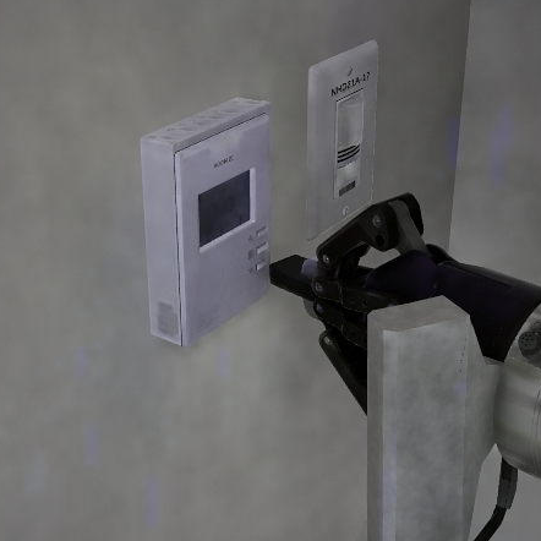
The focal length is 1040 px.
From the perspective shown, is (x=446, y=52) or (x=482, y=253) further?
(x=482, y=253)

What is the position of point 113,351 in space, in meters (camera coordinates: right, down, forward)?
(-0.083, 0.043, 0.549)

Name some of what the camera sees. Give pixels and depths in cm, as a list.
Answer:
- light switch [332,131]: 66.1 cm
- thermostat [202,266]: 55.0 cm

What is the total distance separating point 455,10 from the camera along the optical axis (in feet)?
2.533

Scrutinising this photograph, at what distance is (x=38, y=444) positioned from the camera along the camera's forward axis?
0.520m

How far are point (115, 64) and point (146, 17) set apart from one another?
0.094 feet

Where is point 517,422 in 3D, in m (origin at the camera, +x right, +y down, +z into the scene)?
(0.103, 0.064, 0.437)

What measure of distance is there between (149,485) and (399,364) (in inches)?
10.20

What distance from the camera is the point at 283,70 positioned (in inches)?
23.90

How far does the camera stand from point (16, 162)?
45.7cm

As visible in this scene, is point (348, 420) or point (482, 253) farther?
point (482, 253)

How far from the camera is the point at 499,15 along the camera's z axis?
780 mm

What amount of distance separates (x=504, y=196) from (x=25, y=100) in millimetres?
483

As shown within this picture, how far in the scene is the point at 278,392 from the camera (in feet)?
2.322

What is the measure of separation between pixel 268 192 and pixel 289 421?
0.681ft

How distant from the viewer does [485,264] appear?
869 mm

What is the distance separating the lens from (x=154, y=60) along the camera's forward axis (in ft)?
1.683

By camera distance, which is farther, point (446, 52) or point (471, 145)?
point (471, 145)
